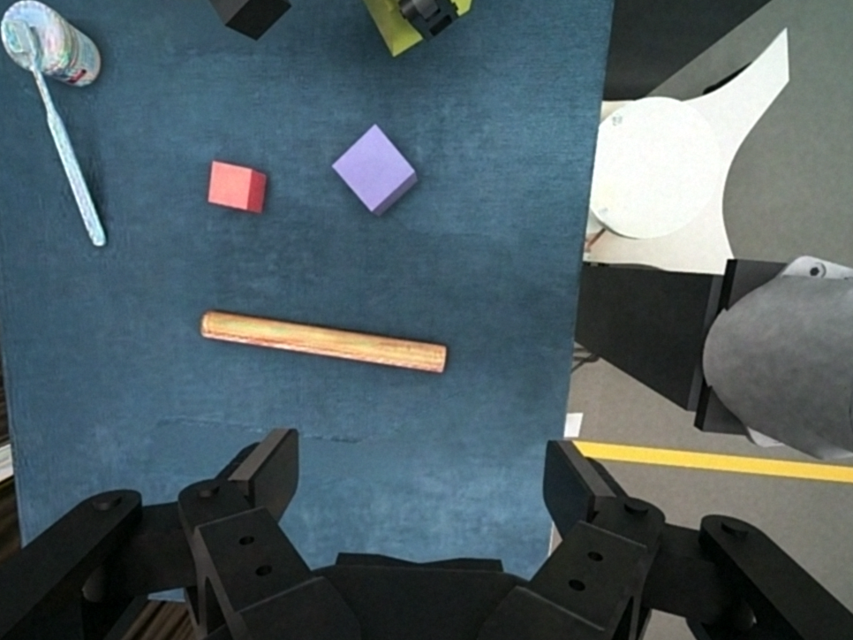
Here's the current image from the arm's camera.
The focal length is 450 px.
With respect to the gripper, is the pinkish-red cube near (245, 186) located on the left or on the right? Left.
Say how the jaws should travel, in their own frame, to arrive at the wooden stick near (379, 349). 4.4 centimetres left, 2.1 centimetres down, 27.7 centimetres forward.
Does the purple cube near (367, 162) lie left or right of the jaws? Left.
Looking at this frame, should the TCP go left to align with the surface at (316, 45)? Yes.
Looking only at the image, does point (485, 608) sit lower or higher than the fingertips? Lower.
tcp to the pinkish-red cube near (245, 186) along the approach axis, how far 26.9 centimetres.
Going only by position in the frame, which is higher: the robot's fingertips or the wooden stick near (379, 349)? The wooden stick near (379, 349).
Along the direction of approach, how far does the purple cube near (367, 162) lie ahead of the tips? 25.2 centimetres.
